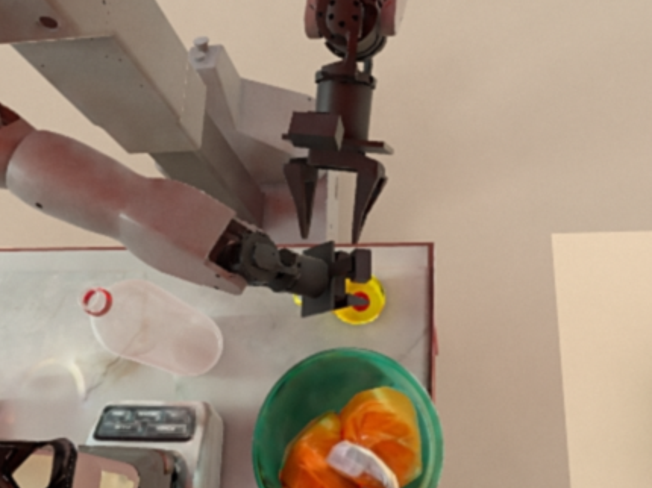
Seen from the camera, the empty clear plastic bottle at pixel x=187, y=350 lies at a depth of 93.0 centimetres.
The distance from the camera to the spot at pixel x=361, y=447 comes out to 88.2 centimetres.
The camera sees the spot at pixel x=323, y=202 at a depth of 188.9 centimetres.
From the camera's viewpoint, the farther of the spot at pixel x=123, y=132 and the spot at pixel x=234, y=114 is the spot at pixel x=234, y=114.
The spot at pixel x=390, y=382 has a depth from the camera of 99.0 centimetres.
